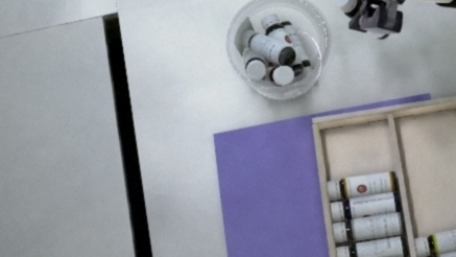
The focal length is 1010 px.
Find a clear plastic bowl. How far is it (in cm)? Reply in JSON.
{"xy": [309, 37], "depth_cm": 123.6}
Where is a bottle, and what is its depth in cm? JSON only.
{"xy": [383, 182], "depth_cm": 114.0}
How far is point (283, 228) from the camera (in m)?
1.149
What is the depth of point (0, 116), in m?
1.209
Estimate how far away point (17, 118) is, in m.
1.207
